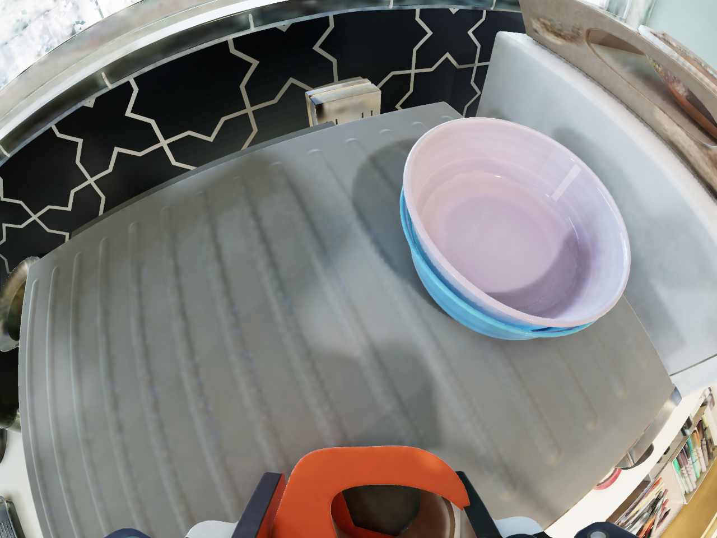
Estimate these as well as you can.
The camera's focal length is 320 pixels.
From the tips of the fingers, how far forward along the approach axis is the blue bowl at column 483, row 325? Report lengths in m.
0.027 m
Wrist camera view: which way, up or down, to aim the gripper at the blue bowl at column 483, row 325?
up
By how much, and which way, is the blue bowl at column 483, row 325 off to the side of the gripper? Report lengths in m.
0.048 m to the right
